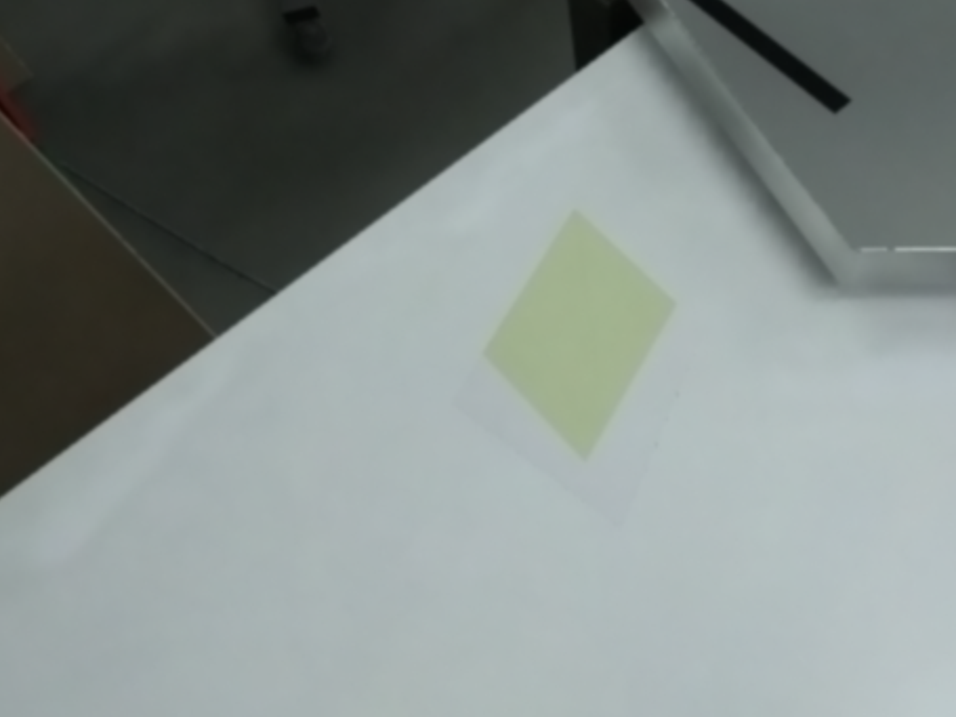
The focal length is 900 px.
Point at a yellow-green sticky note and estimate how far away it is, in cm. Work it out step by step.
Position in the image: (595, 427)
Opposite edges: (534, 466), (653, 280)
Span in pixels = sqrt((653 - 534)**2 + (466 - 280)**2) = 221 px
Physical span ~ 8.2 cm
Depth = focal length * physical span / span in pixels = 900 * 8.2 / 221 = 33.4 cm
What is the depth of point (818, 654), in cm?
27.6
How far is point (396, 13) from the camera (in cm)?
136.7
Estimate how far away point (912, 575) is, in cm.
28.2
